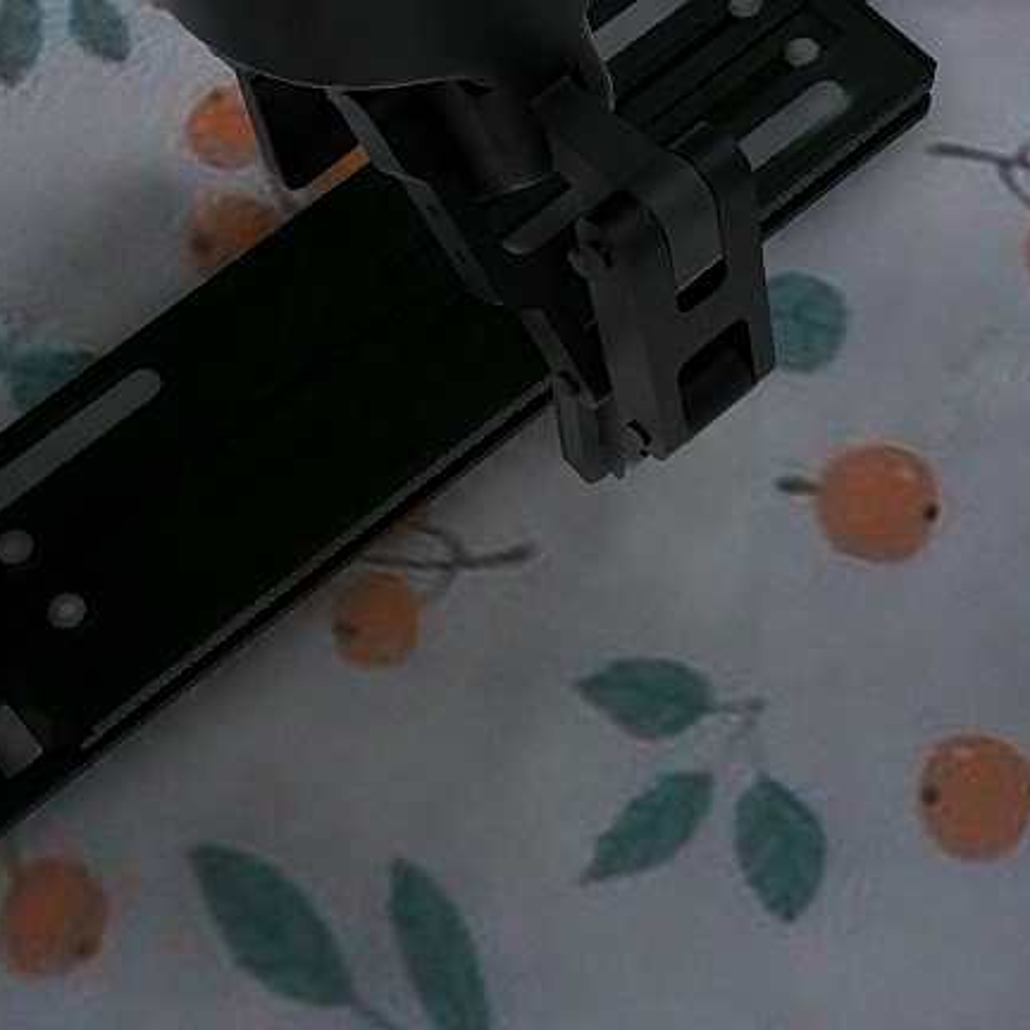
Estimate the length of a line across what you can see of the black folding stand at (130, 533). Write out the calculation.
Actual size ~ 6.6 cm
Edges: (32, 408), (228, 659)
Apparent size = sqrt((228 - 32)**2 + (659 - 408)**2) = 318 px
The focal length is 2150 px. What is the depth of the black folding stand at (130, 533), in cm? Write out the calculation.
Depth = focal length * actual size / apparent size = 2150 * 6.6 / 318 = 44.6 cm
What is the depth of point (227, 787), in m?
0.411
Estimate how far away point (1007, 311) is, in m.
0.437
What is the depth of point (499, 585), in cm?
42.3
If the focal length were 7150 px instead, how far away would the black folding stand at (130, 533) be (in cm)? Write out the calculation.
Depth = focal length * actual size / apparent size = 7150 * 6.6 / 318 = 148.4 cm
